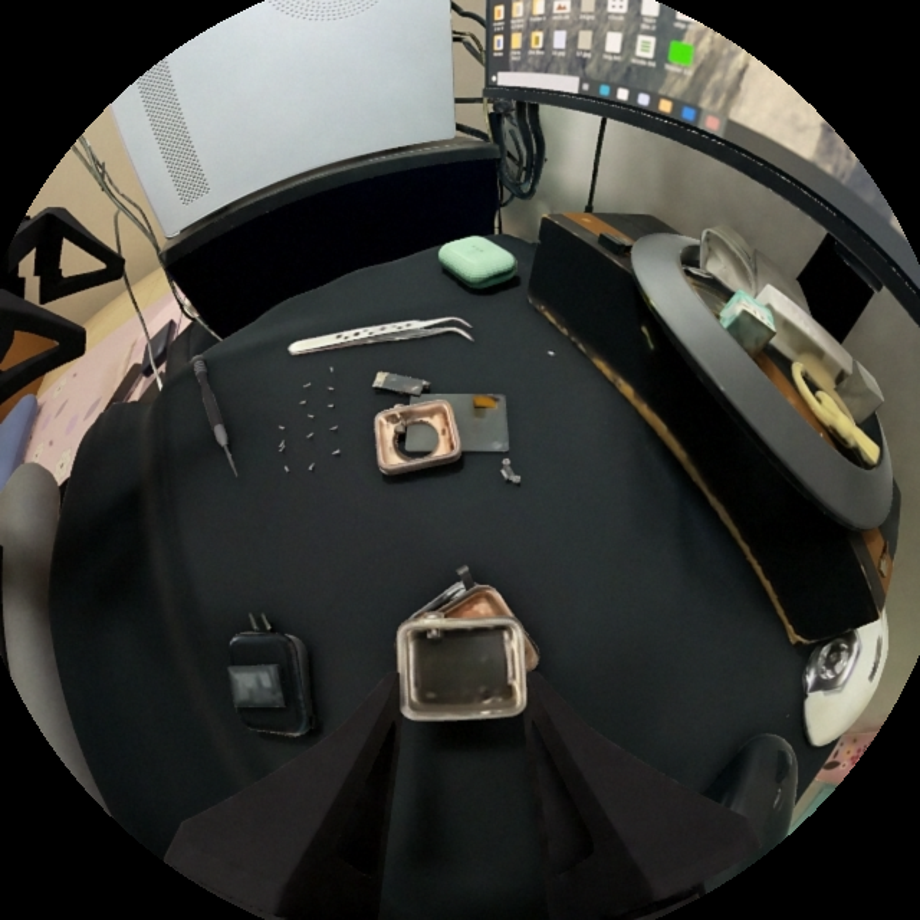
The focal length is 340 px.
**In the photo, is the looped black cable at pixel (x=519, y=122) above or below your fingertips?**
above

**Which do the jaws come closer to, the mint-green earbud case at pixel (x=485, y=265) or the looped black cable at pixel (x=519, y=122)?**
the mint-green earbud case

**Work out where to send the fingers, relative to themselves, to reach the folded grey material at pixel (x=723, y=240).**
0.149 m right, 0.179 m up and 0.080 m forward

